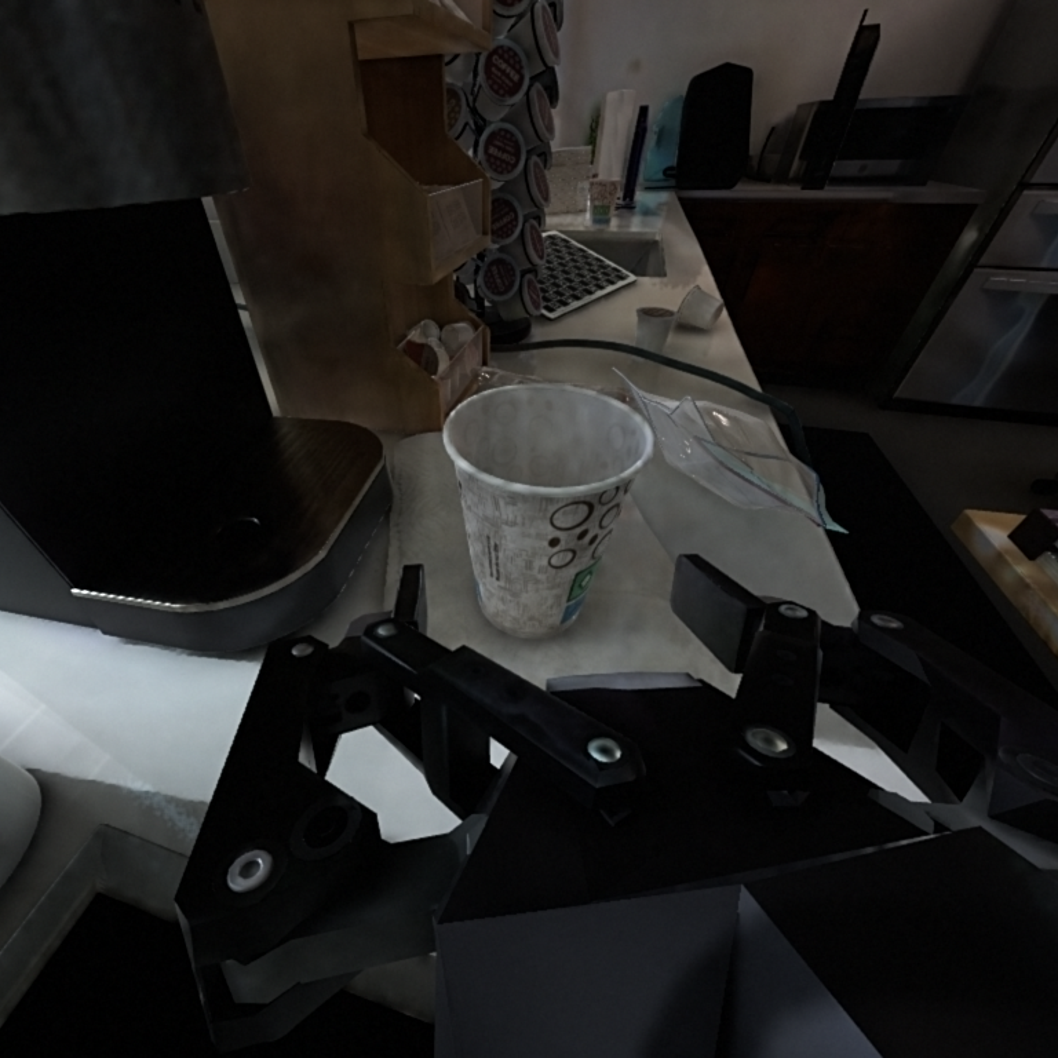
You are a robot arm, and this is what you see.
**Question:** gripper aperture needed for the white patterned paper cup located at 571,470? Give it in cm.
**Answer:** 7.4 cm

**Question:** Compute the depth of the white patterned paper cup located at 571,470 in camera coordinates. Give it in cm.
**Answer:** 24.6 cm

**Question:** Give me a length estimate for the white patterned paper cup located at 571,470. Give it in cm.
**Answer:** 11.5 cm

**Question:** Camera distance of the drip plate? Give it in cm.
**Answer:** 27.9 cm

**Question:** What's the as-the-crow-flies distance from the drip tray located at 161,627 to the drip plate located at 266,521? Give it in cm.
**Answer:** 7.9 cm

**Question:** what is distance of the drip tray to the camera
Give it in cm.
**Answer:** 24.1 cm

